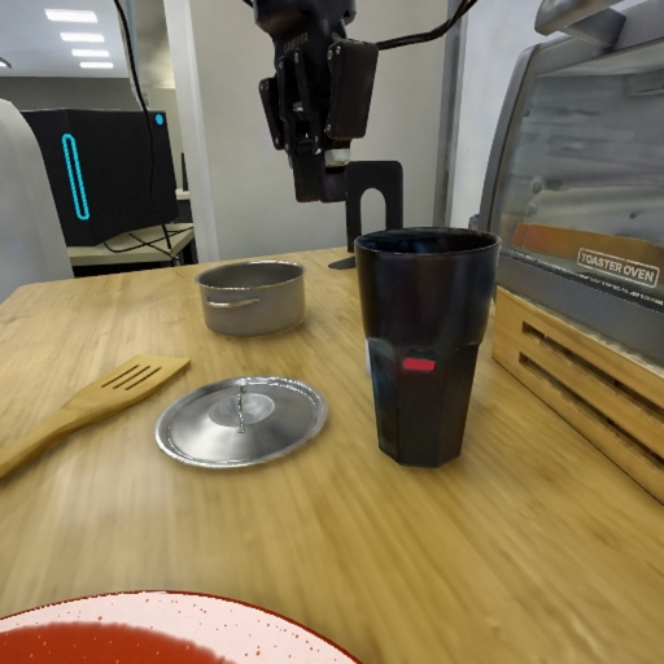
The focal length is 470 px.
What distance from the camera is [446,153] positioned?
937 millimetres

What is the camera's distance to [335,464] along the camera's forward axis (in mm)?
287

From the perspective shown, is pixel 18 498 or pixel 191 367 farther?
pixel 191 367

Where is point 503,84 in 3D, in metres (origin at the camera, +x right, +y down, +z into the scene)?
(0.285, -0.409, 0.782)

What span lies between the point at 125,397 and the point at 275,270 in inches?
10.11

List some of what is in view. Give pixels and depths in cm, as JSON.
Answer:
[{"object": "silver pot lid", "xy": [215, 431], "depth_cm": 31.3}, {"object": "black cup", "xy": [413, 271], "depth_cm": 22.4}, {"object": "wooden slotted spatula", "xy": [97, 397], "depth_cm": 36.4}]

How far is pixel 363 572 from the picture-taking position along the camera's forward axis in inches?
8.42

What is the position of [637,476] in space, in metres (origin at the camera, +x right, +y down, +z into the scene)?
(0.167, 0.079, 0.258)

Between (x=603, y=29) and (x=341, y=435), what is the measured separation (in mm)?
285

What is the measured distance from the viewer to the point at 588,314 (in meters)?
0.286

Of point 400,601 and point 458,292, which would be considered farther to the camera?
point 458,292

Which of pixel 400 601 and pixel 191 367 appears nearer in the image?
pixel 400 601

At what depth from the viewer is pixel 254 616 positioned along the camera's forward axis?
16.9cm

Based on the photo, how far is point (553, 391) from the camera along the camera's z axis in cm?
32.8

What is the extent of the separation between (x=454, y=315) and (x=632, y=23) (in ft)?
0.639

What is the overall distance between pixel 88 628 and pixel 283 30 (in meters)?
0.378

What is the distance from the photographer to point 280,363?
0.426 m

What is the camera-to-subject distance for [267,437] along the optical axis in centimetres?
30.9
